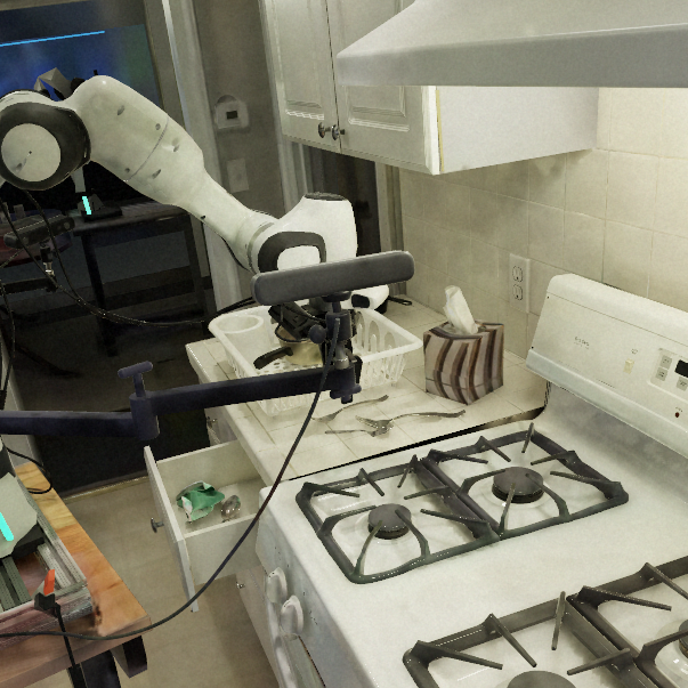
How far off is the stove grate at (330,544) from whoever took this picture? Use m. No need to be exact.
It's roughly 1.1 m from the lens.
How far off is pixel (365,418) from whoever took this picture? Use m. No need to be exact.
It's roughly 1.5 m from the lens.
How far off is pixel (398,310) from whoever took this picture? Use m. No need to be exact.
It's roughly 2.0 m from the lens.
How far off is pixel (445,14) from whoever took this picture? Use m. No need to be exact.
It's roughly 0.9 m from the lens.
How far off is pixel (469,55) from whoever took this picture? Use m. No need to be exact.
It's roughly 0.8 m from the lens.
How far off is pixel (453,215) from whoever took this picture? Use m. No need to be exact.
It's roughly 1.8 m from the lens.
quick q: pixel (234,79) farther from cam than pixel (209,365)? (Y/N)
Y
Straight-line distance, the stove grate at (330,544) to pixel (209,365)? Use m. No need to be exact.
Looks like 0.8 m.
